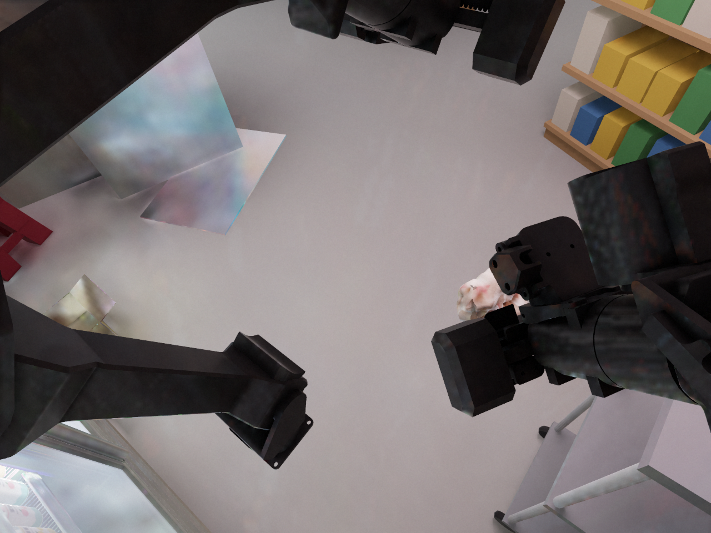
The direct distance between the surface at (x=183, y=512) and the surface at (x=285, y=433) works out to 57.0in.
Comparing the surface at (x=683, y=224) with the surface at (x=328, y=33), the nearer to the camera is the surface at (x=683, y=224).
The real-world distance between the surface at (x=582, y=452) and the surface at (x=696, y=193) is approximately 40.7in.
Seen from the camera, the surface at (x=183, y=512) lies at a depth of 59.9in.
